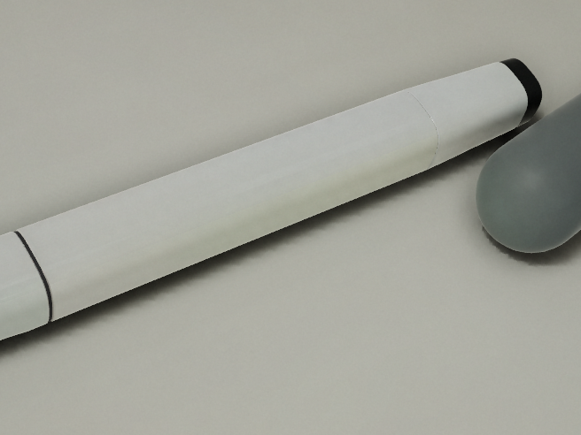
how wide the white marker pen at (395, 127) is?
0.017 metres
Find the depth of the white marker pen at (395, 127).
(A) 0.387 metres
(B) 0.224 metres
B
